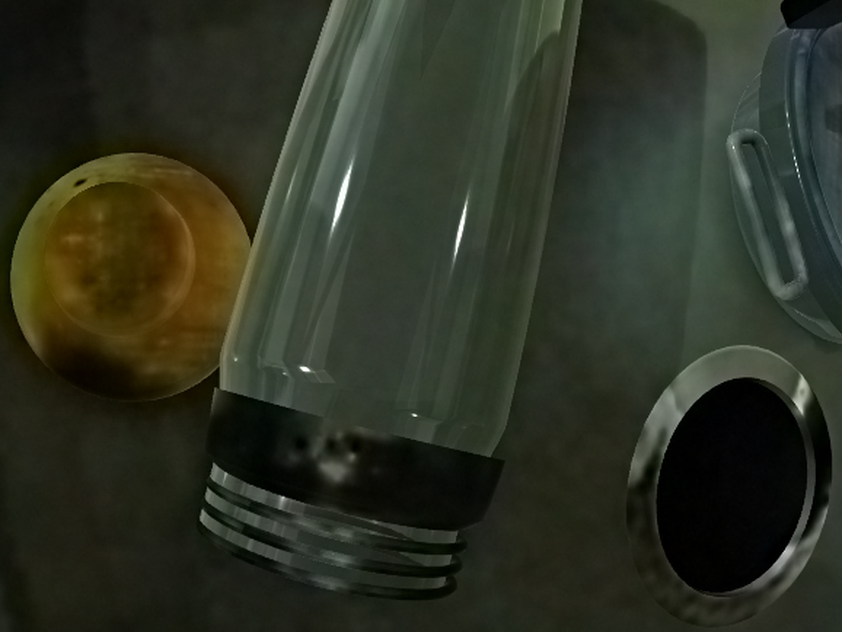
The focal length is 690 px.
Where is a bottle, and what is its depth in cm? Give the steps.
Pixel: (449, 0)
Endpoints: (274, 175), (547, 224)
Size in pixels = sqrt((547 - 274)^2 + (224 - 175)^2) = 277 px
Real size: about 6.3 cm
Distance = focal length * real size / size in pixels = 690 * 6.3 / 277 = 15.7 cm
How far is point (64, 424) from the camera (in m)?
0.172
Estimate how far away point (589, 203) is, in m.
0.223
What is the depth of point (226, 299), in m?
0.167
